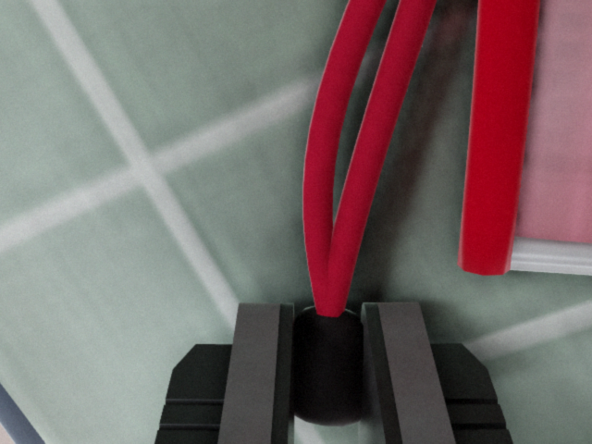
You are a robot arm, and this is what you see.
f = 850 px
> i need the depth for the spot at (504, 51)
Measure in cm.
9cm
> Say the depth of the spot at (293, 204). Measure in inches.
4in
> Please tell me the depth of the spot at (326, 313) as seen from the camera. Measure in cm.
10cm
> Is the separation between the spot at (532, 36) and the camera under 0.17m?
yes
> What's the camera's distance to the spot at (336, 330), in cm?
10cm
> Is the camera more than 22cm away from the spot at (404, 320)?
no
